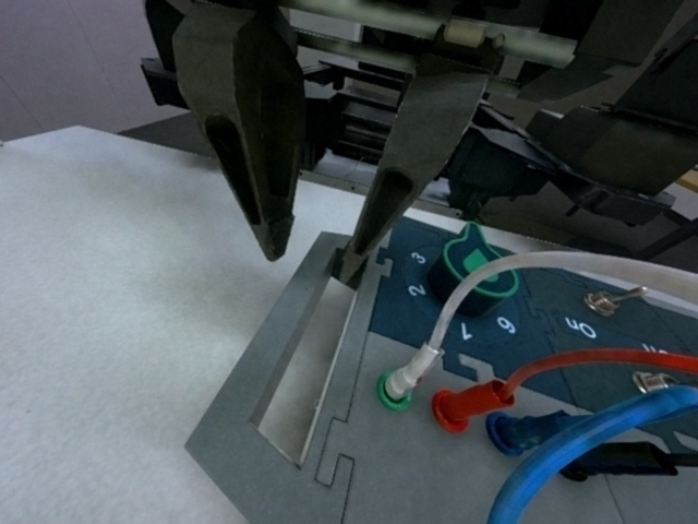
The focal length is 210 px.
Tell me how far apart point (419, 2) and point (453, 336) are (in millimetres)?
141

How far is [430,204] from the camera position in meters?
0.533

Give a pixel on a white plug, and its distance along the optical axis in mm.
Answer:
[404, 386], 72 mm

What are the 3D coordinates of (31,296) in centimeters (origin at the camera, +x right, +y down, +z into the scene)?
(-25.0, 2.7, 16.3)

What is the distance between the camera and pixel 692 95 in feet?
0.754

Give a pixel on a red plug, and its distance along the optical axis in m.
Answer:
[469,406], 0.069 m

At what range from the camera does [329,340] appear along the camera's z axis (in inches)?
7.17

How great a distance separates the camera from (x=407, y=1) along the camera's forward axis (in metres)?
0.072

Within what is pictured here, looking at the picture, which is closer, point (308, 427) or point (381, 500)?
point (381, 500)

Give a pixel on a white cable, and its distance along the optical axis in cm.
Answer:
[678, 287], 2.1 cm

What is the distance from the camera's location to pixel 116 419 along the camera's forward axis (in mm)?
126

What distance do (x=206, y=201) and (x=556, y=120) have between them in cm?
57.6

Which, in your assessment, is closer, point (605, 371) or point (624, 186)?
point (605, 371)

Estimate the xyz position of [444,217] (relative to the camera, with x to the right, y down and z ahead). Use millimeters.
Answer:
(165, -77, 361)

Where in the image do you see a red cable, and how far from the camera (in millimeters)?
(661, 358), 34 millimeters

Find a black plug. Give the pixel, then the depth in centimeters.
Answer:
(601, 461), 6.7 centimeters

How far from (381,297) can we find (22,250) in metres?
0.321

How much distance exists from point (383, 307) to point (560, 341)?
104mm

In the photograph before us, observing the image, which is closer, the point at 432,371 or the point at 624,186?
the point at 432,371

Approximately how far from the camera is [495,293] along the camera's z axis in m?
0.104

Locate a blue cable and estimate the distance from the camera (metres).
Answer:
[527, 481], 0.030 metres

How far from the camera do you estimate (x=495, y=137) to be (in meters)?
0.364

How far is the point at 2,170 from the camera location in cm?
24.9
